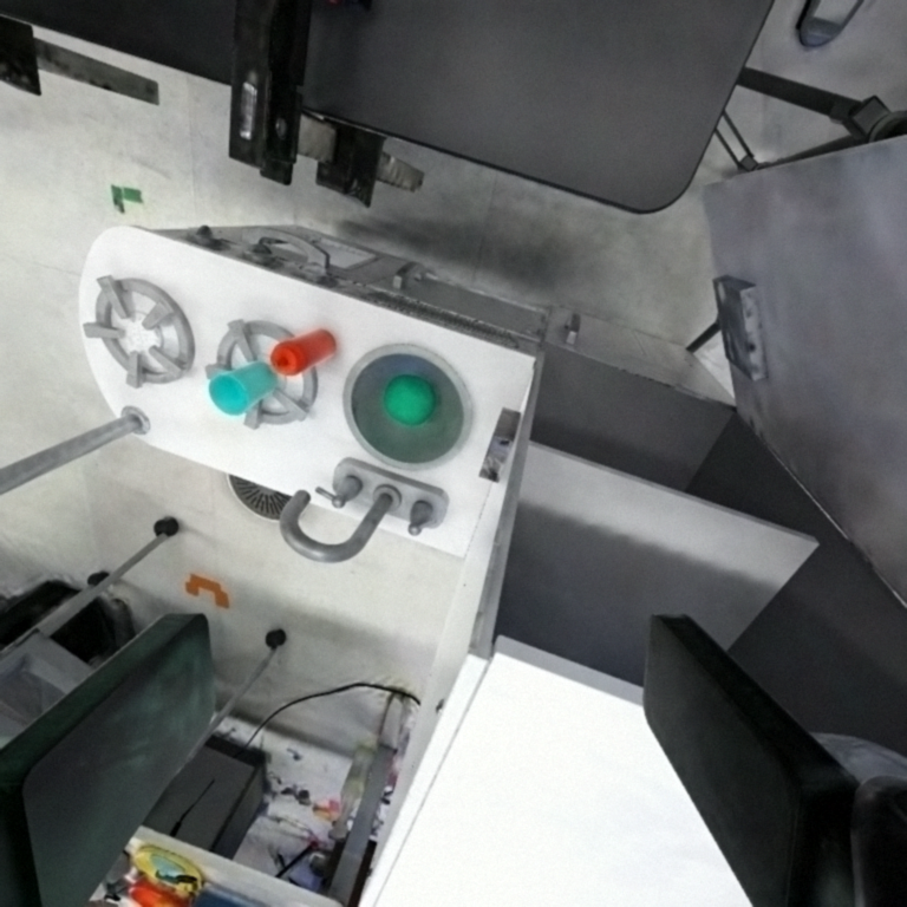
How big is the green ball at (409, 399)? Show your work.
Real span ≈ 6.6 cm
Edges: (386, 387), (433, 411)
Span in pixels = √((433 - 386)² + (411 - 387)²) = 53 px
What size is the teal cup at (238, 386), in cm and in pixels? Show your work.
Real span ≈ 7.6 cm
Edges: (216, 405), (267, 364)
Span in pixels = √((267 - 216)² + (405 - 364)²) = 65 px
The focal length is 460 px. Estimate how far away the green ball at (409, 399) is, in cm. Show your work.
Distance = focal length · real span / span in pixels = 460 · 6.6 / 53 = 57.3 cm
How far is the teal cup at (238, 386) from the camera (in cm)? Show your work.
Distance = focal length · real span / span in pixels = 460 · 7.6 / 65 = 53.8 cm
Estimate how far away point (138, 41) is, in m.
0.221
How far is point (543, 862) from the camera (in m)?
0.236
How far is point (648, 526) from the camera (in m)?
0.381
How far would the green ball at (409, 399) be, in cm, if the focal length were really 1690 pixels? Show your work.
Distance = focal length · real span / span in pixels = 1690 · 6.6 / 53 = 210.5 cm
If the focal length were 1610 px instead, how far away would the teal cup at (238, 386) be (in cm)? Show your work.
Distance = focal length · real span / span in pixels = 1610 · 7.6 / 65 = 188.2 cm
